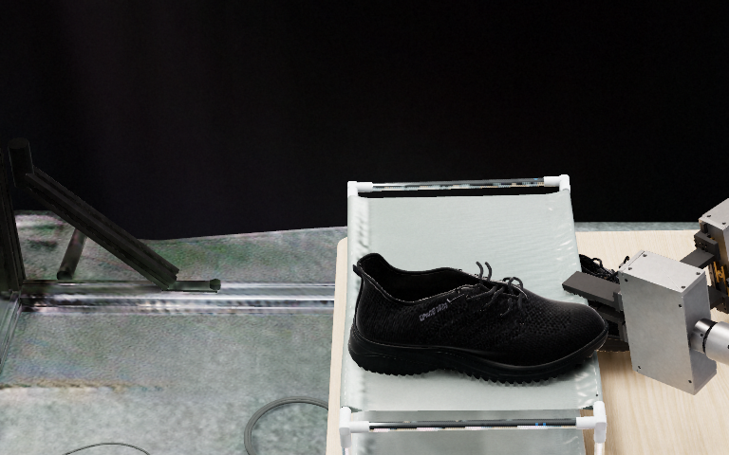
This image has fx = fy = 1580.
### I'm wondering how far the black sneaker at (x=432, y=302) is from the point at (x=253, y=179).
161 centimeters

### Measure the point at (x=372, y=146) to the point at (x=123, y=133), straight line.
50 centimeters

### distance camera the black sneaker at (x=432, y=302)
163 centimeters

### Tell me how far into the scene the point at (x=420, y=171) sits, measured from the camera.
324 centimeters

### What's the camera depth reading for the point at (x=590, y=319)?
166 centimeters

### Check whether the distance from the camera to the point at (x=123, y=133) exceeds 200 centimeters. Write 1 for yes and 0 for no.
1

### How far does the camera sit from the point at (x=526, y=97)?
312 centimeters

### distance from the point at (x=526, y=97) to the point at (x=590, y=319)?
150 centimeters

